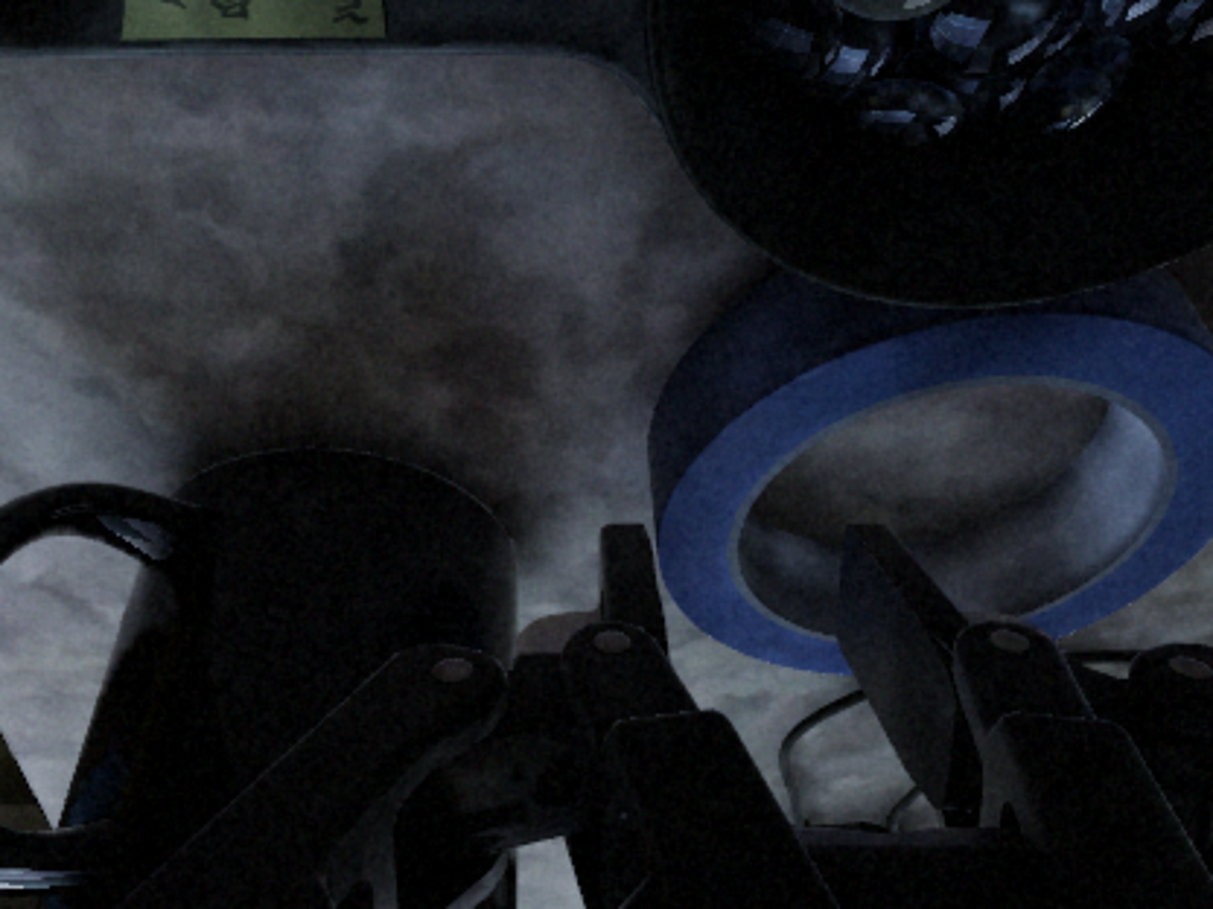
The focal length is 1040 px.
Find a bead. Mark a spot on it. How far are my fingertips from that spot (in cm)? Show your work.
Where the fingertips would meet: pixel (739, 576), depth ≈ 16.9 cm
Bead: pixel (905, 106), depth ≈ 13.1 cm
Ahead = object depth - fingertip depth = 13.1 - 16.9 = -3.8 cm
Right of the fingertips ≈ 1.5 cm
Down from the fingertips ≈ -6.5 cm
Straight-line distance = √(ahead² + right² + down²) = √((-3.8)² + 1.5² + (-6.5)²) = 7.7 cm
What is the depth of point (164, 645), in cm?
17.8
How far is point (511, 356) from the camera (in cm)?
19.0
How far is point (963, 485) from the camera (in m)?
0.222
